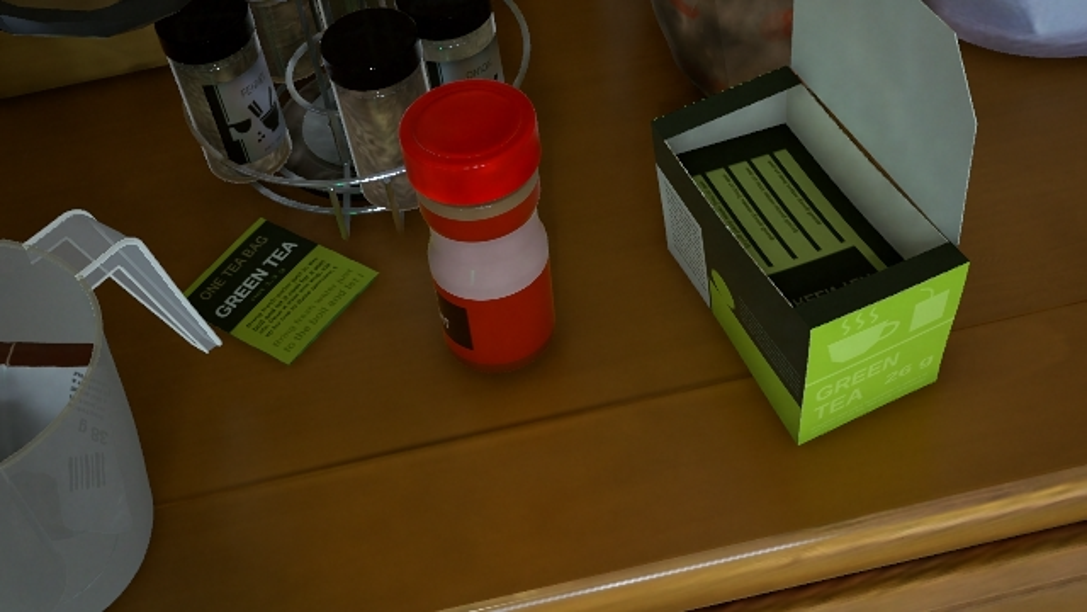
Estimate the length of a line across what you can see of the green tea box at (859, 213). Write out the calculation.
Actual size ≈ 14.1 cm
Edges: (767, 73), (945, 344)
Apparent size = √((945 − 767)² + (344 − 73)²) = 324 px
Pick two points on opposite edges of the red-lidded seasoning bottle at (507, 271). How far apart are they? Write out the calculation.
Actual size ≈ 5.0 cm
Edges: (433, 285), (549, 264)
Apparent size = √((549 − 433)² + (285 − 264)²) = 118 px
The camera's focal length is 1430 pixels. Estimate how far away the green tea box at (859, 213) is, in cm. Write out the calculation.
Depth = focal length × actual size / apparent size = 1430 × 14.1 / 324 = 62.2 cm
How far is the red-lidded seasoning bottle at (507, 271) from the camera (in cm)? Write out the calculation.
Depth = focal length × actual size / apparent size = 1430 × 5.0 / 118 = 60.6 cm
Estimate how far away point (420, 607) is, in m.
0.56
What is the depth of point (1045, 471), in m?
0.57
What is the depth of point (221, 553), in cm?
58.9
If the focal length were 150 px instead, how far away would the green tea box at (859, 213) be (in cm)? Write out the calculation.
Depth = focal length × actual size / apparent size = 150 × 14.1 / 324 = 6.5 cm
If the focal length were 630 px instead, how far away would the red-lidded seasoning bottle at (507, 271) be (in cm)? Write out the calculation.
Depth = focal length × actual size / apparent size = 630 × 5.0 / 118 = 26.7 cm
